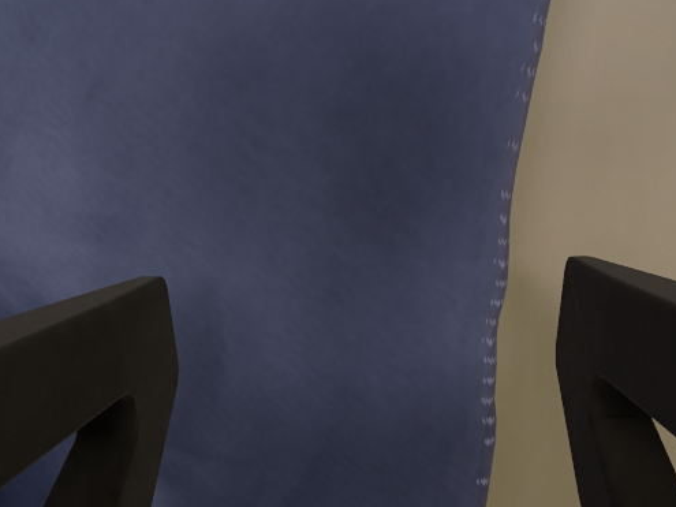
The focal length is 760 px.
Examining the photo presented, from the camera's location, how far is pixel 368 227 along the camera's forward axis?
0.361ft

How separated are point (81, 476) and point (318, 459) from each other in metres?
0.048

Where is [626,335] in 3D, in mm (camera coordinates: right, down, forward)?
(24, 7, 63)

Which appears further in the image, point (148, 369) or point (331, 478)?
point (331, 478)

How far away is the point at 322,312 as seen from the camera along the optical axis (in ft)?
0.374

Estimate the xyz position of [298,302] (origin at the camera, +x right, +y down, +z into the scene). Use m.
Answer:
(-0.006, 0.007, 0.115)

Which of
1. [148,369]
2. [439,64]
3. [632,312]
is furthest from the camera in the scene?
[439,64]

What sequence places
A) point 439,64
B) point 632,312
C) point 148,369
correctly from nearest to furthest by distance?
point 632,312
point 148,369
point 439,64

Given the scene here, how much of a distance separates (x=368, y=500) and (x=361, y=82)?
62 millimetres

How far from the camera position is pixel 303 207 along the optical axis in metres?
0.113

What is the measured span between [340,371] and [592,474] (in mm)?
48

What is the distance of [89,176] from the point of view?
0.124m

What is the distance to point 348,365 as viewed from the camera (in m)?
0.114

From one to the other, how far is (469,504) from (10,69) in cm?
10.1

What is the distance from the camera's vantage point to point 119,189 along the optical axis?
4.83 inches

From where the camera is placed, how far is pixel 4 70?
0.127m

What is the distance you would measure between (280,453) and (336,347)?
0.77 inches

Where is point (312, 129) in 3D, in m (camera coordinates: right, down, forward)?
(-0.004, -0.018, 0.111)

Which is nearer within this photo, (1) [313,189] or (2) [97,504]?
(2) [97,504]

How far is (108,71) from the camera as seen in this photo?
0.121 m

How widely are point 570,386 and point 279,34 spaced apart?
0.212 feet

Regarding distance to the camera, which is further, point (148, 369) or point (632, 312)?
point (148, 369)

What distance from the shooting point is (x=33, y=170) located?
128 millimetres
